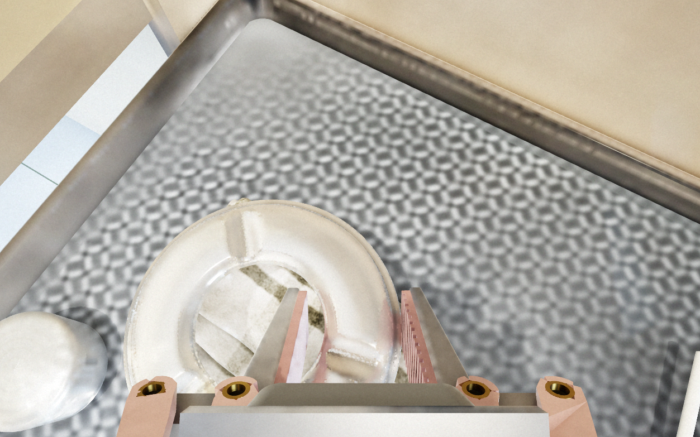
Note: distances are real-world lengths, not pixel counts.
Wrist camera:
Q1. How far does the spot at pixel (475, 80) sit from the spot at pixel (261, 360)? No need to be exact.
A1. 19 centimeters

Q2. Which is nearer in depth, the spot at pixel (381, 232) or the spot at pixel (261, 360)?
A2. The spot at pixel (261, 360)

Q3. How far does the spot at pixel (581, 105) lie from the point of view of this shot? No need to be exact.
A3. 22 centimeters

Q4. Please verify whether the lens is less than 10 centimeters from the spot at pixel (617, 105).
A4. No

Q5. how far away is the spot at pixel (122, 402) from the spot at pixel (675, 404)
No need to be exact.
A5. 25 centimeters

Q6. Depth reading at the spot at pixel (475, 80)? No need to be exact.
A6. 24 centimeters

